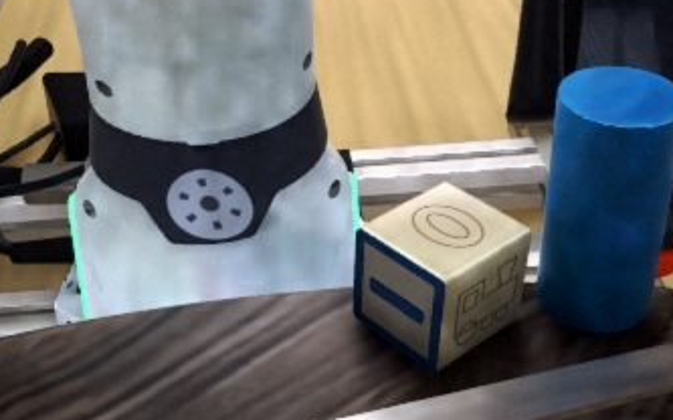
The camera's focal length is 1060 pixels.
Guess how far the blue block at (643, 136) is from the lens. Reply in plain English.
23.3 cm, roughly.
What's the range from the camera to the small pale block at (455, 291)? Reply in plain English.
Roughly 24.1 cm.
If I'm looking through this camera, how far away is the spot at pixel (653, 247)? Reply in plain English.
Roughly 25.5 cm.
